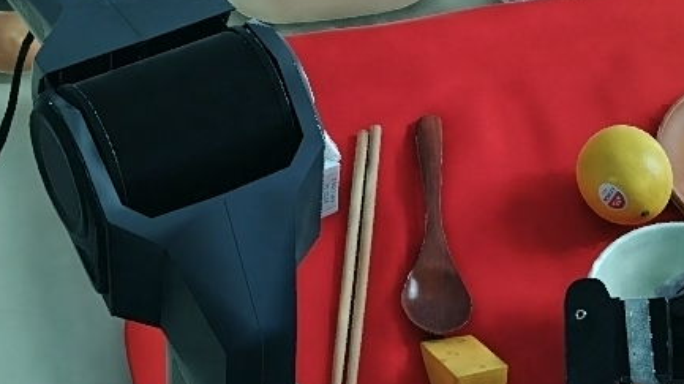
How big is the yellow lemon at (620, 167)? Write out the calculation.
Physical span ~ 6.2 cm
Opposite edges: (602, 130), (647, 221)
Span in pixels = sqrt((647 - 602)**2 + (221 - 130)**2) = 102 px
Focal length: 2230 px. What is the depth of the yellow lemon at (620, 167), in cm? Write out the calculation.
Distance = focal length * physical span / span in pixels = 2230 * 6.2 / 102 = 135.5 cm
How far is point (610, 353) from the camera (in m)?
1.129
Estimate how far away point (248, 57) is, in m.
0.835
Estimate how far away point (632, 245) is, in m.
1.320
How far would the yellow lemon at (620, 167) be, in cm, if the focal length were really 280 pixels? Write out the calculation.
Distance = focal length * physical span / span in pixels = 280 * 6.2 / 102 = 17.0 cm
